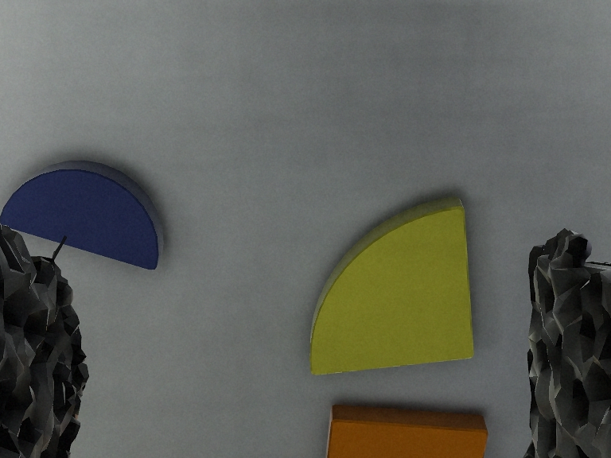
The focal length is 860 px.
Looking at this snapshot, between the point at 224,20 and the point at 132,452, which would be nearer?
the point at 224,20

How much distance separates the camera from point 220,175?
0.13 metres

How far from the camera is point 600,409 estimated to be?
5.4 cm

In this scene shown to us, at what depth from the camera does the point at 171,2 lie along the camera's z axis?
0.394ft

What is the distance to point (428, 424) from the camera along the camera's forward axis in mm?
140

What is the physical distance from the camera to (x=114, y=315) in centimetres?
13.9

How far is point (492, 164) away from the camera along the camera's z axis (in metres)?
0.13

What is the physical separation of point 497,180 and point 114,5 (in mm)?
61

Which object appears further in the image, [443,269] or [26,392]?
[443,269]

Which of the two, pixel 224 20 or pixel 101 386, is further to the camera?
pixel 101 386

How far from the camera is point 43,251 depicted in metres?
0.14

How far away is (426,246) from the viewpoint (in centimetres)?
12.8

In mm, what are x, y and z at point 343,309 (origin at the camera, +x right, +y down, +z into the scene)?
(6, 12, 132)

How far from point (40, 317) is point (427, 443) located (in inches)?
3.49

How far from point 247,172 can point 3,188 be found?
3.6 cm

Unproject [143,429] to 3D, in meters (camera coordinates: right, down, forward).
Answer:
(-0.027, 0.034, 0.147)

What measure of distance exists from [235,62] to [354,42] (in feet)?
0.06
